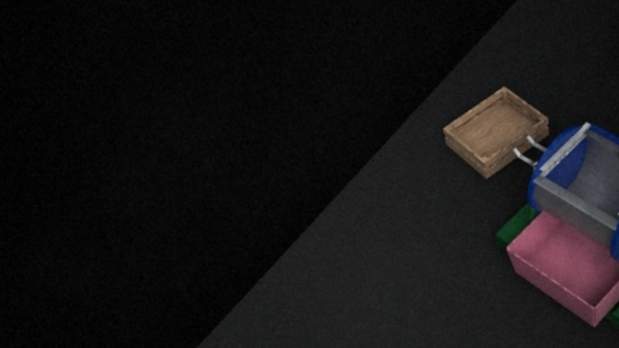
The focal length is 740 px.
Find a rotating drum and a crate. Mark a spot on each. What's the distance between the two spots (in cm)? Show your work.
Rotating drum: pixel (587, 179), depth ≈ 86.2 cm
Crate: pixel (485, 150), depth ≈ 102.8 cm
Difference across the image ≈ 9.2 cm
Depth difference = 102.8 - 86.2 = 16.6 cm
Distance = sqrt(difference across the image^2 + depth difference^2) = sqrt(9.2^2 + 16.6^2) = 19.0 cm
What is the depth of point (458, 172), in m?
1.023
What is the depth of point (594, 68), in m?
1.083
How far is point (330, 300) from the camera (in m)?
0.943
